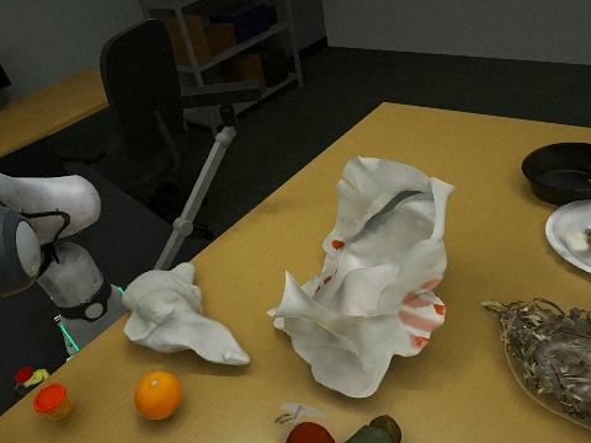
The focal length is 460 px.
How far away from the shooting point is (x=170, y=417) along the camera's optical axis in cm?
70.3

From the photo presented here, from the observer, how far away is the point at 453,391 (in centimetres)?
67.0

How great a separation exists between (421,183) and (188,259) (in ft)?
2.309

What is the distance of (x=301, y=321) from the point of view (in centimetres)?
75.1

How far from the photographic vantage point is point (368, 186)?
2.705ft

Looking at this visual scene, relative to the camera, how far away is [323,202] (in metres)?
1.103

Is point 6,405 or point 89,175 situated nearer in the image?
point 6,405

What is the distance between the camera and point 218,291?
3.009ft

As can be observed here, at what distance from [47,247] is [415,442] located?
739 millimetres

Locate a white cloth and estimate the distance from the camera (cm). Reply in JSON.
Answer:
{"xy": [181, 325], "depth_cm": 77.4}

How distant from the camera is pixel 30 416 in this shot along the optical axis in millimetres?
744

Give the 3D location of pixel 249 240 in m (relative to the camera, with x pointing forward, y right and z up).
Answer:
(1.033, -0.105, -0.044)

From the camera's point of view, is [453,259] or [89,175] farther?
[89,175]

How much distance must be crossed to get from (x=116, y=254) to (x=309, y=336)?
2.524 feet

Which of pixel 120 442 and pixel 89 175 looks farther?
pixel 89 175

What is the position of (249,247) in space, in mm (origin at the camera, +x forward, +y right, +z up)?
(1011, -103, -59)

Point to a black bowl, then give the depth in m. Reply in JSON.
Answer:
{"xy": [552, 174], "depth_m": 1.038}

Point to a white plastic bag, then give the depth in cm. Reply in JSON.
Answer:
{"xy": [345, 305], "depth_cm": 80.3}

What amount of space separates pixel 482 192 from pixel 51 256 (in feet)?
2.974

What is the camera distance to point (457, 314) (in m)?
0.779
